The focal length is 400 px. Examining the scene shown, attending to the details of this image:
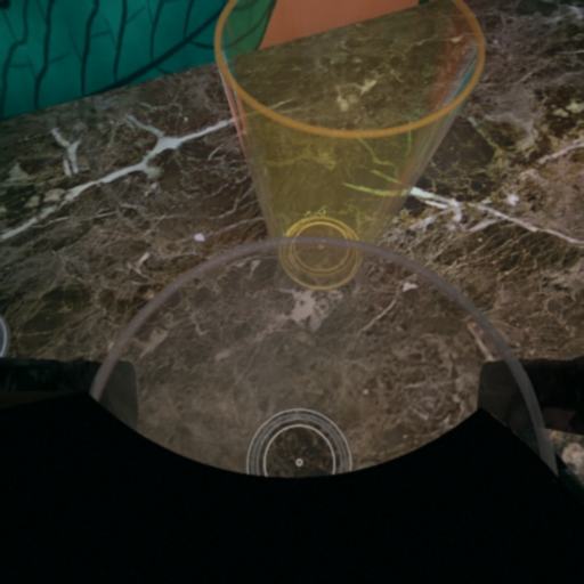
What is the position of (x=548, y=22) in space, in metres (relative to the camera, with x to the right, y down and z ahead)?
(0.221, -0.233, 0.345)

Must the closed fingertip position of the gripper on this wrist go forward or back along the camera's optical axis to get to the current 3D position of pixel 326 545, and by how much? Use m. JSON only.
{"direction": "back", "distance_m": 0.078}

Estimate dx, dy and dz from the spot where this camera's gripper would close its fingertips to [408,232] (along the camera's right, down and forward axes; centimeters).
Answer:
(7.2, -6.3, 16.5)

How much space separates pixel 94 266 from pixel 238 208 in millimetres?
99

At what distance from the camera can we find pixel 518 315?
236 millimetres

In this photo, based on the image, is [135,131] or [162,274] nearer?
[162,274]

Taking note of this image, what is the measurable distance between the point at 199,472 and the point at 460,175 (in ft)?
0.990

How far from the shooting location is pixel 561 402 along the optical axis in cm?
6.6

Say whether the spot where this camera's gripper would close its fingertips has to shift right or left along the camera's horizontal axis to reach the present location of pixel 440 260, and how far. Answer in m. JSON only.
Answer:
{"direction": "right", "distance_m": 0.090}

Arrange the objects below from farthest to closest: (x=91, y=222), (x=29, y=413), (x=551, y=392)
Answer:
(x=91, y=222), (x=551, y=392), (x=29, y=413)

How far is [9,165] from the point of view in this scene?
0.282 m

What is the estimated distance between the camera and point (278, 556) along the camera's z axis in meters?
0.017

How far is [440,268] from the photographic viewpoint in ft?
0.816

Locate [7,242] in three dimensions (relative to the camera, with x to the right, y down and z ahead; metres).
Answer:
(-0.183, -0.032, 0.257)

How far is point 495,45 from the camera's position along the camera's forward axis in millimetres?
333

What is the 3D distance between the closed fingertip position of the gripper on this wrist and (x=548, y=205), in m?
0.254

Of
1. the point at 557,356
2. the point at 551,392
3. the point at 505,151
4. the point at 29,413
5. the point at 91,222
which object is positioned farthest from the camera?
the point at 505,151

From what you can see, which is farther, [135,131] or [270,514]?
[135,131]

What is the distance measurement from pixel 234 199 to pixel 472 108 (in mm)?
195

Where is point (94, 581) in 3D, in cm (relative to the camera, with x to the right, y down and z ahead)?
(-0.9, 1.3, 1.7)

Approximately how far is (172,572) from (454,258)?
0.854 ft

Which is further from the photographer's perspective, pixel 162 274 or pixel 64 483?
pixel 162 274

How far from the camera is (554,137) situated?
292mm

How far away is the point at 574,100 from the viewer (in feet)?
1.006

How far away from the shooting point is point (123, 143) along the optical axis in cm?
29.0

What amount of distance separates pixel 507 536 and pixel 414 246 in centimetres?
25.1
